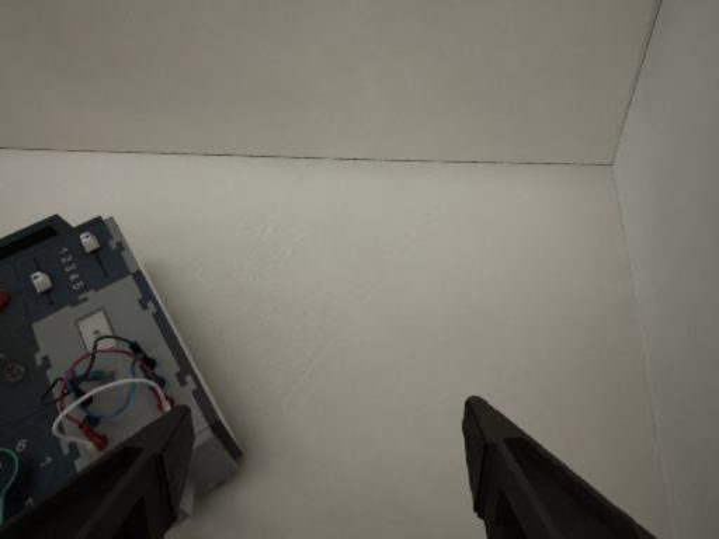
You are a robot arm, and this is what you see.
Which of pixel [406, 228] and pixel [569, 473] is at the greater distance from the camera?
[1] pixel [406, 228] [2] pixel [569, 473]
[1]
Can you tell how far pixel [389, 534] is from the camera?
[1] 44.5 cm [2] 27.8 cm
[1]
In terms of distance from the camera, does pixel [405, 166] exceed pixel [615, 434]?
[1] Yes [2] No
[1]
Tell me how far into the scene pixel [179, 360] sits, measured from the camera.
[1] 13.7 cm [2] 47.2 cm [3] 31.2 cm [4] 20.7 cm
[2]
What distance separates pixel [320, 188] from the camera?
[1] 73.6 cm [2] 37.4 cm [3] 19.1 cm [4] 144.5 cm
[1]
